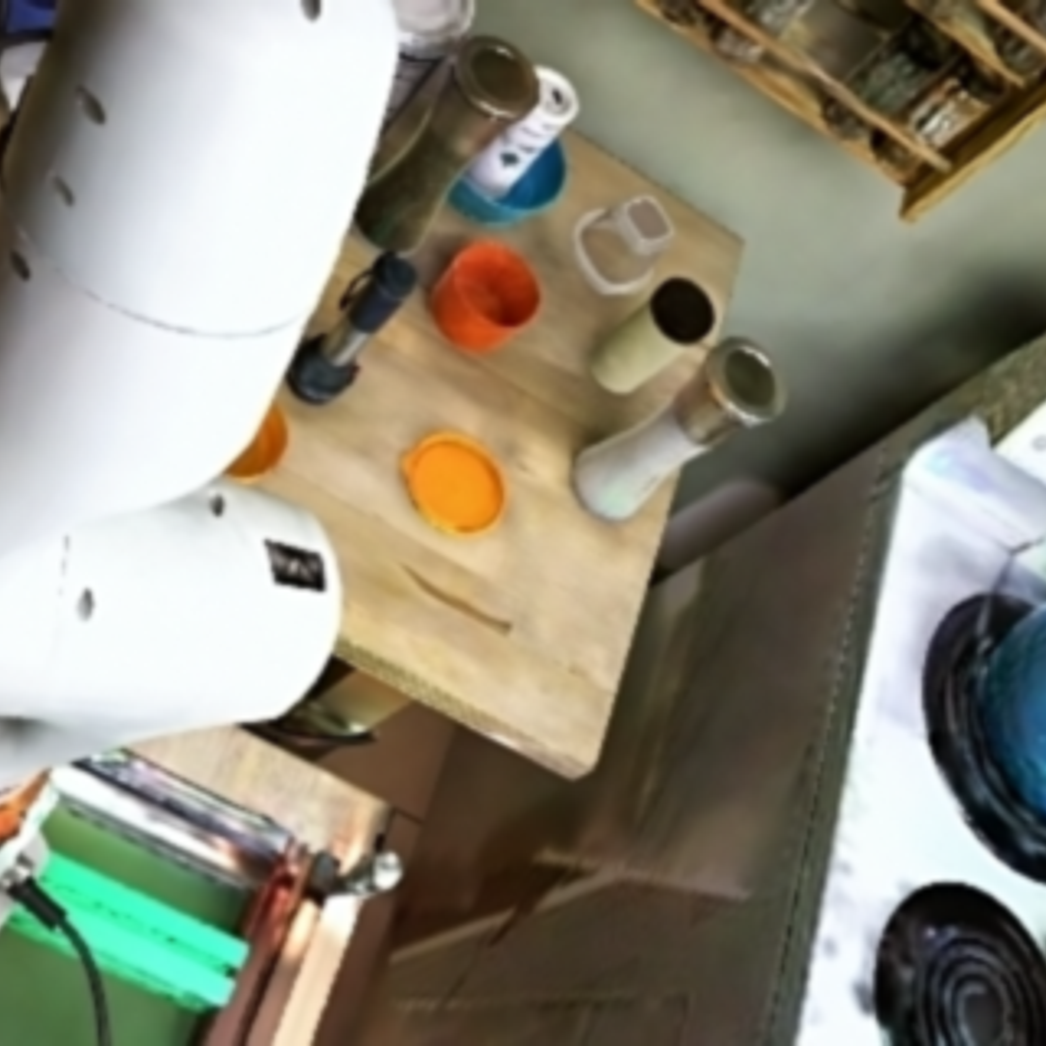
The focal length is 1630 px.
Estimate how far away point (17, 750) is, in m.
0.700
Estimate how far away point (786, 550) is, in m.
1.549
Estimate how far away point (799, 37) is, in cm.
125.0
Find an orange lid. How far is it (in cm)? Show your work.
Location: (446, 482)
Opposite edges: (415, 445), (493, 522)
Span in the image = sqrt((493 - 415)^2 + (522 - 445)^2) = 110 px
Real span: about 7.9 cm
Depth = focal length * real span / span in the image = 1630 * 7.9 / 110 = 117.1 cm
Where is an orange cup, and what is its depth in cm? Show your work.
Location: (475, 289)
Opposite edges: (444, 336), (522, 258)
Span in the image = sqrt((522 - 444)^2 + (336 - 258)^2) = 110 px
Real span: about 8.5 cm
Depth = focal length * real span / span in the image = 1630 * 8.5 / 110 = 126.0 cm
